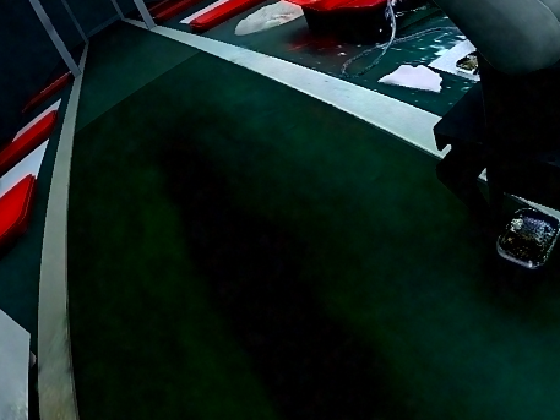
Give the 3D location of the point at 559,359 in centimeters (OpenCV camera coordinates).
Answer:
(15.7, 8.7, 18.5)

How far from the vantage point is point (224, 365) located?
11.25 inches

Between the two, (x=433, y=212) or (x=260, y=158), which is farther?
(x=260, y=158)

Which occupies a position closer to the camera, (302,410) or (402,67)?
(302,410)

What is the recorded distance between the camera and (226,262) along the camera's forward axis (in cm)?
36.8

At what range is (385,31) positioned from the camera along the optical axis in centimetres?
58.0

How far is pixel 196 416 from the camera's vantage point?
0.859 feet

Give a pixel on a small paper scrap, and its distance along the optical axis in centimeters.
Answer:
(413, 78), 45.3 centimeters

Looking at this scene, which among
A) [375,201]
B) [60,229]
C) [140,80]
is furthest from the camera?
[140,80]

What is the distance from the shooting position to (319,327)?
0.910 feet

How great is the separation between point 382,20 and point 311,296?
0.47m

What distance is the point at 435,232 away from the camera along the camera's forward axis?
11.57 inches

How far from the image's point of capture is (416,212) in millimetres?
317

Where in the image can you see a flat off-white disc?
[266,14]

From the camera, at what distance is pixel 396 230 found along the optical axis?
1.023ft

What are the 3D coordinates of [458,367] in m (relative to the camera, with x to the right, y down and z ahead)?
(0.103, 0.094, 0.213)

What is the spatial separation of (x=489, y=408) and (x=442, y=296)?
0.08m

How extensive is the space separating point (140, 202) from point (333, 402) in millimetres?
384

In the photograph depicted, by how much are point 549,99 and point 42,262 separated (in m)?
0.60
